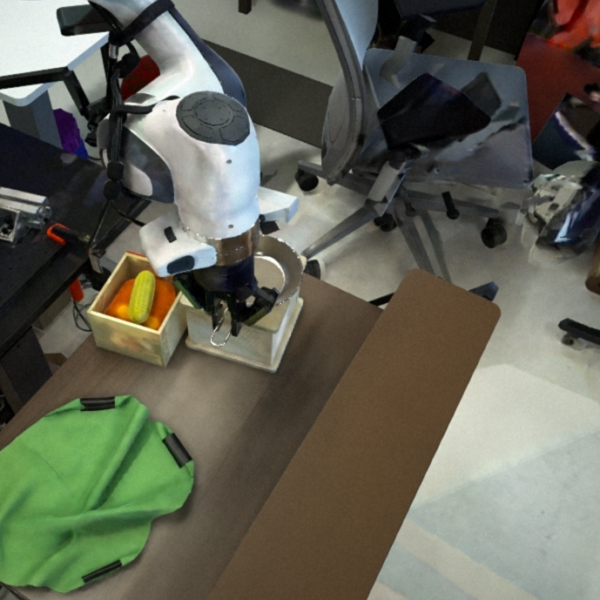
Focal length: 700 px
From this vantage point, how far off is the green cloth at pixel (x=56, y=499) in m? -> 0.925 m
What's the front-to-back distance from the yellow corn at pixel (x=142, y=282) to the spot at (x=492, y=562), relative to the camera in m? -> 0.568 m
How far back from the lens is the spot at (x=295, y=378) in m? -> 1.064 m
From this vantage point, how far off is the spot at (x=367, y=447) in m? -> 0.862 m
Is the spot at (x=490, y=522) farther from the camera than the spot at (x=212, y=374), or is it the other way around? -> the spot at (x=490, y=522)
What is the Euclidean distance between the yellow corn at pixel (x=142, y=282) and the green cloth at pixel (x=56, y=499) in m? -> 0.323 m
